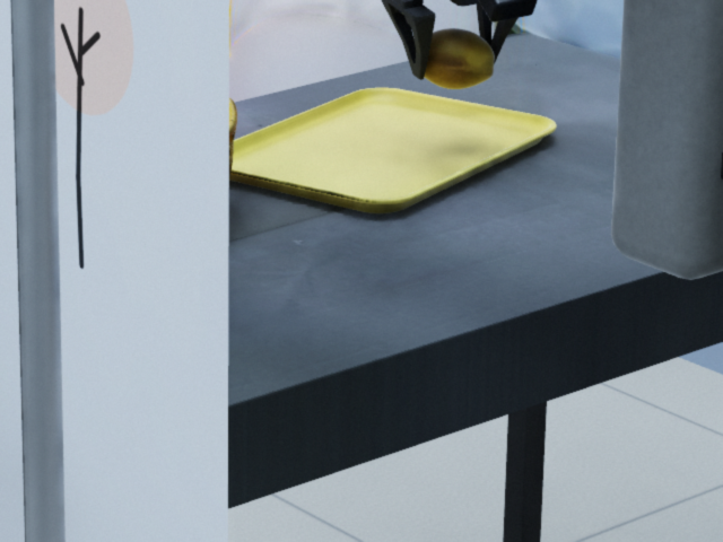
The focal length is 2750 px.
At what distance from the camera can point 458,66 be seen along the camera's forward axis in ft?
7.939

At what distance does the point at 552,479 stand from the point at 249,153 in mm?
1246

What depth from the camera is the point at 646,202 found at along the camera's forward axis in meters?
1.996

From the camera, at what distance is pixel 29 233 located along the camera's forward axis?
5.096 feet

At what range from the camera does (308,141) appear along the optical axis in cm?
250.3

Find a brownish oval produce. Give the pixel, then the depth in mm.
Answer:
[469, 67], 2423 mm

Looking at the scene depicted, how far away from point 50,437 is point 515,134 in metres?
1.013

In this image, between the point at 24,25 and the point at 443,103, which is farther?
the point at 443,103

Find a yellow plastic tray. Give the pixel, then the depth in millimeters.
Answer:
(364,149), 2483 millimeters

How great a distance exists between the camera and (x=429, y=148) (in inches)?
98.02

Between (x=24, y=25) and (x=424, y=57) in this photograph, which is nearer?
(x=24, y=25)

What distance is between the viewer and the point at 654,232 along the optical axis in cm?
199.6

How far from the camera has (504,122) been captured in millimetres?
2558

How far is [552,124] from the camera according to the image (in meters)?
2.516

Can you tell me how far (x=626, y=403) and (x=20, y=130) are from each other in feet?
7.834

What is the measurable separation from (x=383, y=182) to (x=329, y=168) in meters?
0.059

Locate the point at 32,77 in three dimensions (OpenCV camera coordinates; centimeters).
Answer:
(-18.2, -10.7, 152.1)

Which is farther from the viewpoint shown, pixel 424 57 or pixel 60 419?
pixel 424 57

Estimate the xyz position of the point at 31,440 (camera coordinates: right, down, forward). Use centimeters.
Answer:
(-19.2, 9.9, 159.9)
